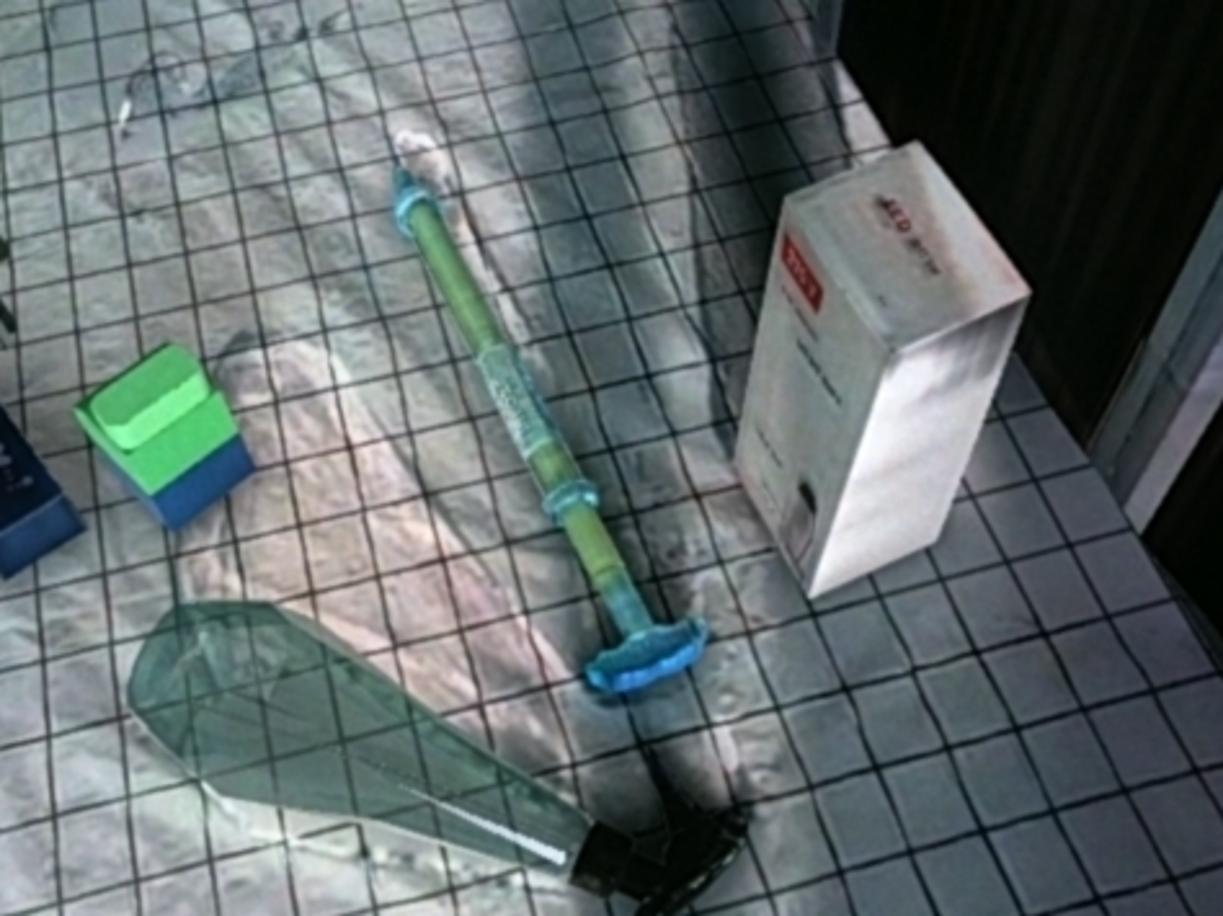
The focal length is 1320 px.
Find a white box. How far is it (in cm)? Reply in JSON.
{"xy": [891, 439], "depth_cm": 61.7}
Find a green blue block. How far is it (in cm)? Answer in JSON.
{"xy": [153, 424], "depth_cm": 70.7}
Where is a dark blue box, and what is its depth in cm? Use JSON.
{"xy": [11, 486], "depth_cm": 74.8}
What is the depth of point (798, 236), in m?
0.588
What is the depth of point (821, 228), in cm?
58.1
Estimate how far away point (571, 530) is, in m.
0.743
